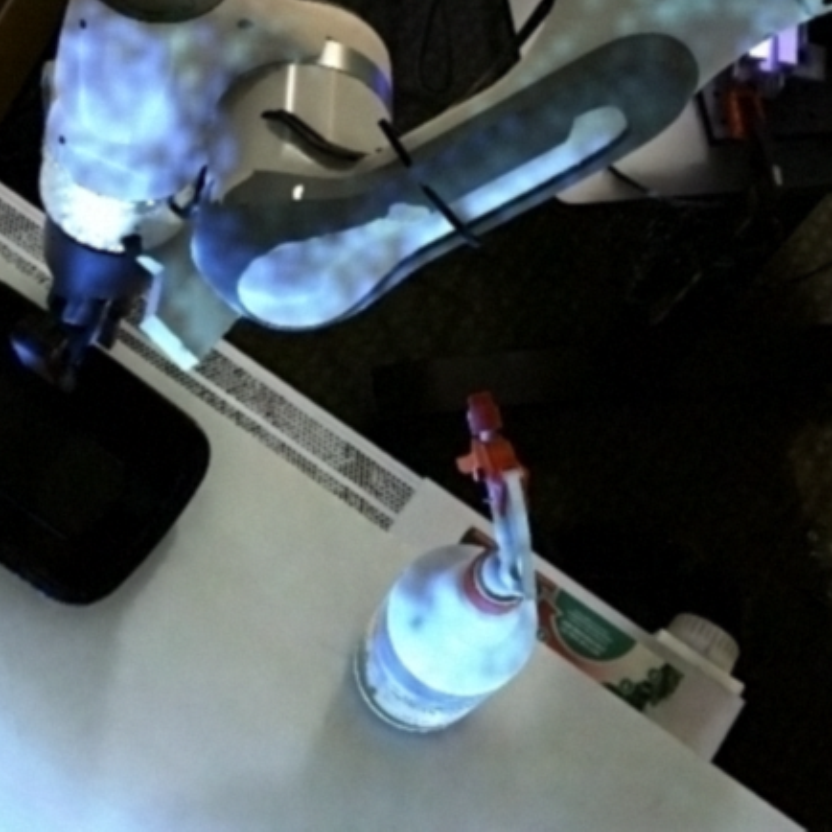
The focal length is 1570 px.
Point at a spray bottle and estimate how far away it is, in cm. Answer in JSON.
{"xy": [432, 681], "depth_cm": 87.3}
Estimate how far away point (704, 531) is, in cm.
192.6
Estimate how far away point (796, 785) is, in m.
1.822
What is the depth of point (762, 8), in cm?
69.8
